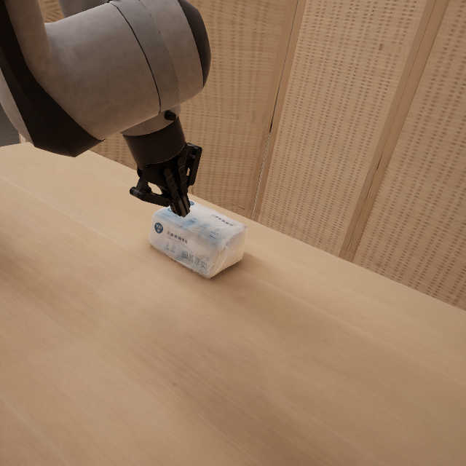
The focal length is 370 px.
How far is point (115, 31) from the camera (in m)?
0.282
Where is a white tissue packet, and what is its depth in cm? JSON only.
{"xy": [215, 242], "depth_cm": 57.8}
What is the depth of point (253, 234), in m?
0.753
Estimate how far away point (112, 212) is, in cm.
74.9
